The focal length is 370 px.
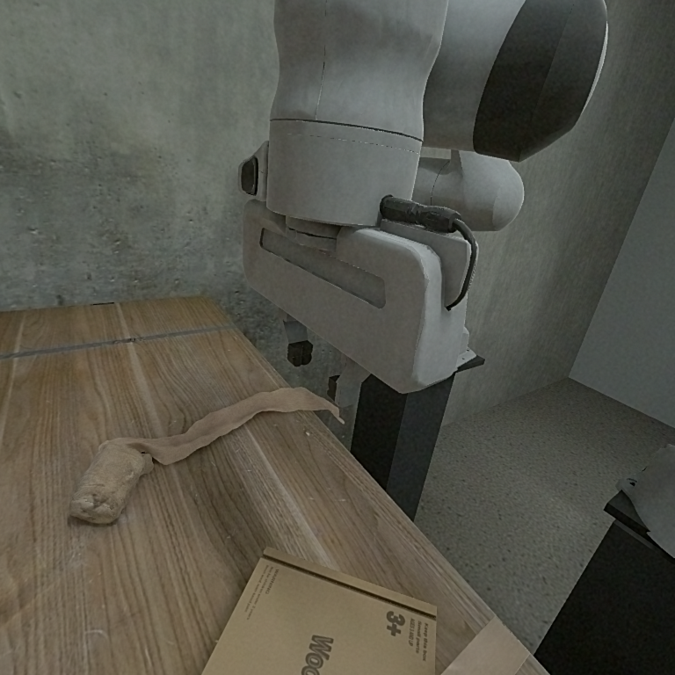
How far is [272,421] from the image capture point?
564 mm

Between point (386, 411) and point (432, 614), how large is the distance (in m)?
0.528

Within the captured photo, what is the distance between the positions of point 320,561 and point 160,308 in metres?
0.737

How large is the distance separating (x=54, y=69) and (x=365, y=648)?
100.1 centimetres

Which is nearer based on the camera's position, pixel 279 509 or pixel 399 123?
pixel 399 123

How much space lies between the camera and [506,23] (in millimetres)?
207

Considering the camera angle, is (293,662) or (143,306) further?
(143,306)

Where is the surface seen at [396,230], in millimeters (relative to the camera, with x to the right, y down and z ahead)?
(31, -55, 193)

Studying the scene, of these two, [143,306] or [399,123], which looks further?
[143,306]

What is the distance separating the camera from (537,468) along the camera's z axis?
5.865ft

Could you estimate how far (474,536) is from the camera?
4.604 feet

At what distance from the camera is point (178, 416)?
550 mm

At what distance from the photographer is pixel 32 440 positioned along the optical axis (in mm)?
474

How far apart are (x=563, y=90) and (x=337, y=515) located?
423mm

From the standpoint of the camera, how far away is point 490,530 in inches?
56.58

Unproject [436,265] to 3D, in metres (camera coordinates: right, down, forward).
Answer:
(0.045, -0.033, 0.171)

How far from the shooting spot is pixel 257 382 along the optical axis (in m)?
0.656
